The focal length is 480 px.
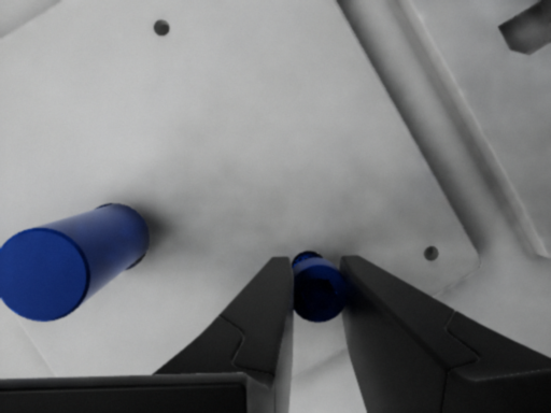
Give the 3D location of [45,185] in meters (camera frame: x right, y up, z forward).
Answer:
(-0.057, 0.005, 0.119)

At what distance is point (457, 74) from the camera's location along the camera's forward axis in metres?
0.12

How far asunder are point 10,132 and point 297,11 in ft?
0.25

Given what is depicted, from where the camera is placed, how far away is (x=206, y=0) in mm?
116

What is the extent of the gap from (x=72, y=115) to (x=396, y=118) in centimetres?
8.0

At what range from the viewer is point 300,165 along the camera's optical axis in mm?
121

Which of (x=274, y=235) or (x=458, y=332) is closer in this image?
(x=458, y=332)

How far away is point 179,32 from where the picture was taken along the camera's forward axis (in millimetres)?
117

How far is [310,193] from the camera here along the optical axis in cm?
12.2

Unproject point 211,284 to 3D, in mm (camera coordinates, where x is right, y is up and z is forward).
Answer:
(-16, -20, 123)

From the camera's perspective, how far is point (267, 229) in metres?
0.12

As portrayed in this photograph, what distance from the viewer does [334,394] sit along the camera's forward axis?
0.14 m

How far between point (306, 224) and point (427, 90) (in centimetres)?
4.8

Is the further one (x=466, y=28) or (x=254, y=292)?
(x=466, y=28)

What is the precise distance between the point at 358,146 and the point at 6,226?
0.09 meters

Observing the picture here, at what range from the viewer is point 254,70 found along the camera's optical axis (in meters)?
0.12

